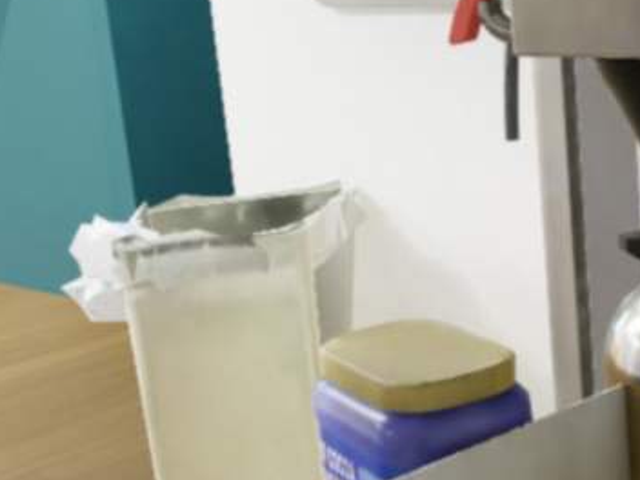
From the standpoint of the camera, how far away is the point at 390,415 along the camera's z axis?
1.044 m

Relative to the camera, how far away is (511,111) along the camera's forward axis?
1202 mm

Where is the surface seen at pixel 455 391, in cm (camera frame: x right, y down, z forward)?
(8.5, 9.5, 103.3)

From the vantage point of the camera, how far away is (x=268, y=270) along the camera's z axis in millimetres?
2824

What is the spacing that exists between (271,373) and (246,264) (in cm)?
20.1

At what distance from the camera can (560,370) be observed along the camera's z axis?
1.662 metres

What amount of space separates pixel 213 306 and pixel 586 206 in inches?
52.98

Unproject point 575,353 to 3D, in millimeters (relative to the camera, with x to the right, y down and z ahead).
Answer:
(255, 113, 1642)

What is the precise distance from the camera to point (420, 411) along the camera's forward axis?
1.033 m

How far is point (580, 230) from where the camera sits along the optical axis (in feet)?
5.312

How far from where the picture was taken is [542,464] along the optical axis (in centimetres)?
106.0

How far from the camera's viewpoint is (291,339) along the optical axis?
284.9 cm

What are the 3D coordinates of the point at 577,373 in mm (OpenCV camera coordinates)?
(258, 134, 1647)

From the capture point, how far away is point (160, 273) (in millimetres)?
2843
